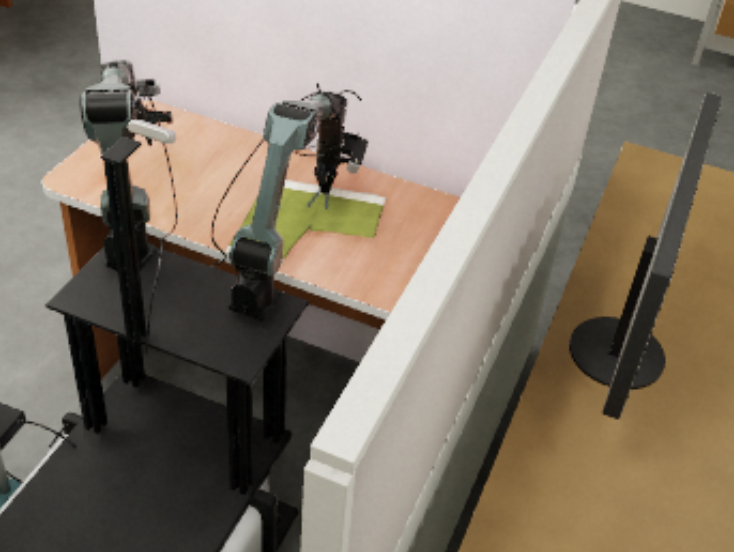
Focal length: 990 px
estimated depth of point 576,103 (cm) = 210
distance camera to point 587,420 (cm) = 192
depth of point 433,170 (cm) = 242
